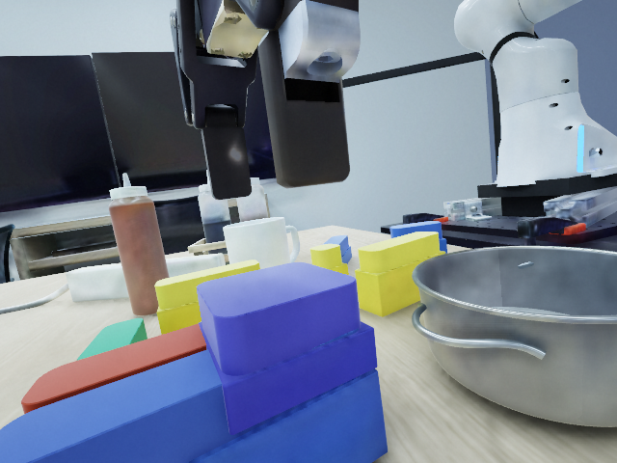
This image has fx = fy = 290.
Input: Please determine how far apart the metal pot at 514,354 and the point at 324,290 are. A rough figure will do.
Output: 9 cm
Input: Please determine how far apart the point at 496,345 and the dark purple blue block at 277,344 are. A rough figure will do.
Output: 9 cm
Input: Please determine how far apart the point at 530,53 and the red brown sauce bottle at 147,253 are. A rough figure will do.
Output: 66 cm
Input: Please determine how far apart the point at 244,2 and the point at 176,284 are. A rough figure will do.
Output: 22 cm
Input: Please determine how far apart the point at 148,240 and the point at 221,302 are. A rough figure will do.
Output: 28 cm
Input: What's the camera's distance to the metal pot at 514,354? A rough figure will do.
Output: 12 cm
Input: camera to the red brown sauce bottle at 147,253 distance pls
A rough figure will do.
Output: 33 cm
Input: What distance is the point at 244,2 from the camera at? A rough figure will do.
Output: 7 cm
